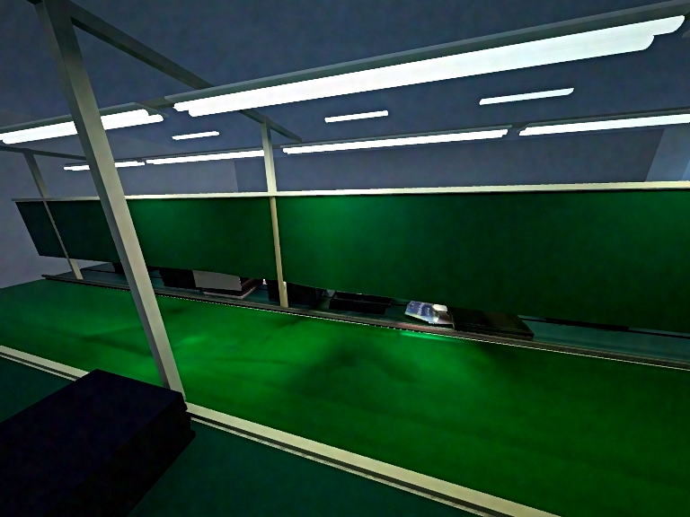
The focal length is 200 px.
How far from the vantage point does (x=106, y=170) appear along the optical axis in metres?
0.557

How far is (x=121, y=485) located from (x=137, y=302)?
468 millimetres

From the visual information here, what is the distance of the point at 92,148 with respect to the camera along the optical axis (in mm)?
530

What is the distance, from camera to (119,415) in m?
0.584

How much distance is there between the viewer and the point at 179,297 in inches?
69.64

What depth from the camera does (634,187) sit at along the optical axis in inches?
33.27

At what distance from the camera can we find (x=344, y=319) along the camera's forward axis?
139.7cm

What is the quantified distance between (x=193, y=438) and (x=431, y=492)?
2.501ft

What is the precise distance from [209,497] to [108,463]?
0.264 m

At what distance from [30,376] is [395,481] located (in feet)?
5.436

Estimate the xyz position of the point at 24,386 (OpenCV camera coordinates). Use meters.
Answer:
(-1.417, 0.566, 0.903)

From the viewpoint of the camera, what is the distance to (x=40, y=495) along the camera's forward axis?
0.426 m

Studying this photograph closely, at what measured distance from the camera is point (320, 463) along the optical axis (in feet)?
2.048

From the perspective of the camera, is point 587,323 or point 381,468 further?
point 587,323

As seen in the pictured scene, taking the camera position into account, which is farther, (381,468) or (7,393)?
(7,393)

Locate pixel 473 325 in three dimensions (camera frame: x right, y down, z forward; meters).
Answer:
(0.767, 0.401, 1.222)

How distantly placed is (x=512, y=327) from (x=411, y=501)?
1095 millimetres

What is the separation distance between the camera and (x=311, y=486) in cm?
57.4

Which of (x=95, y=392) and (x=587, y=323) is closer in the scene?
(x=95, y=392)

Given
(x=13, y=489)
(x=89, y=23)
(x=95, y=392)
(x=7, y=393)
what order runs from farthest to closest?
(x=7, y=393) > (x=95, y=392) > (x=89, y=23) > (x=13, y=489)

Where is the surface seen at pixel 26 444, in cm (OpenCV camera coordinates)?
(-80.4, 47.1, 51.5)

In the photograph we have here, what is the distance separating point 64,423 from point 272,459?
581 mm

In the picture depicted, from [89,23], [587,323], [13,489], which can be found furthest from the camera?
[587,323]
